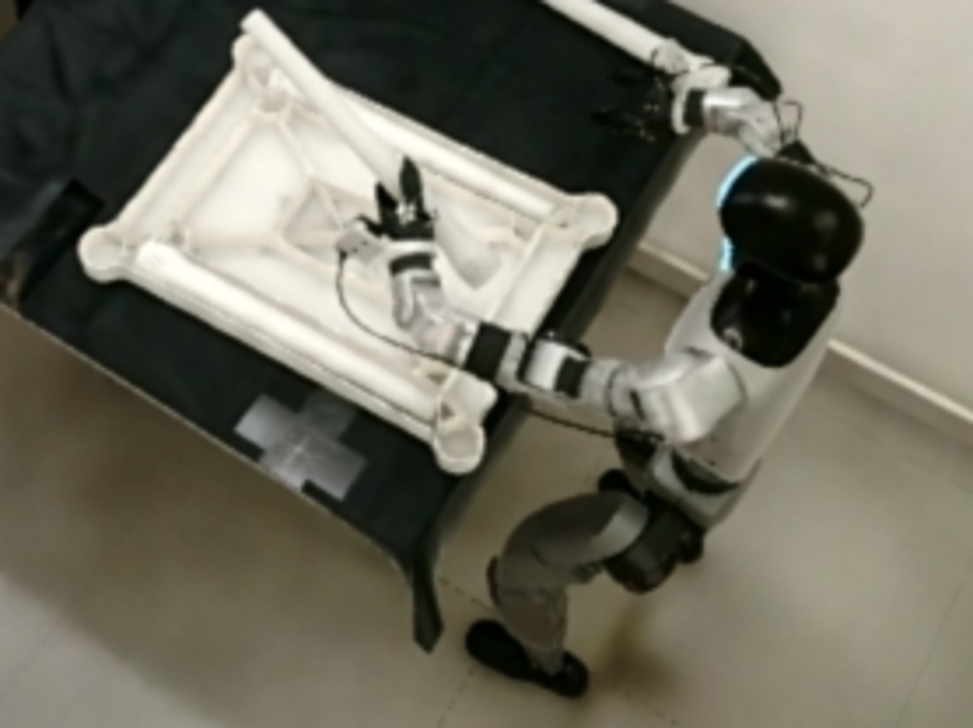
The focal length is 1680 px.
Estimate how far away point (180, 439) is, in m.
2.89
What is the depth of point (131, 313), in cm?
216.8
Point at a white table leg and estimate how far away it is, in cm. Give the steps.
Pixel: (306, 78)
Endpoints: (250, 14), (398, 180)
Size in pixels = sqrt((398 - 250)^2 + (180 - 14)^2) = 222 px
Actual size: about 26.4 cm
Depth = focal length * actual size / size in pixels = 1680 * 26.4 / 222 = 199.8 cm
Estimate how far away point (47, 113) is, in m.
2.34
